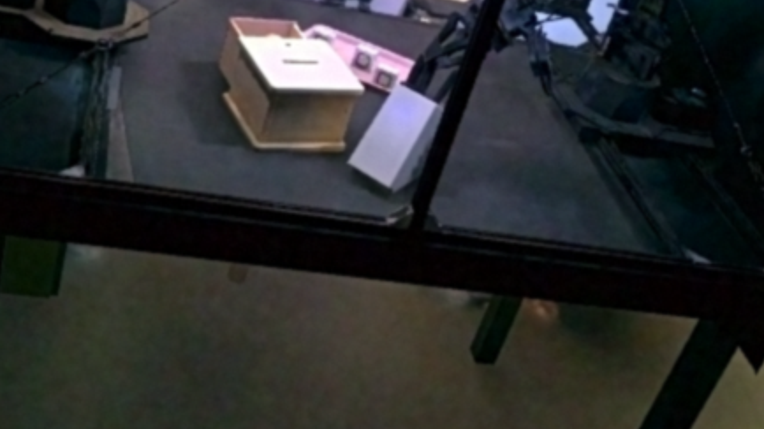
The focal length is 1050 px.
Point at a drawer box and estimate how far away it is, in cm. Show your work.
Location: (261, 99)
Edge pixels: (231, 85), (362, 85)
Span in the image = 362 − 231 = 131 px
Real span ≈ 20.5 cm
Depth = focal length × real span / span in the image = 1050 × 20.5 / 131 = 164.3 cm
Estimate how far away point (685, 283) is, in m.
1.518
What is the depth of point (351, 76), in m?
1.553
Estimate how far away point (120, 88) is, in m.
1.571
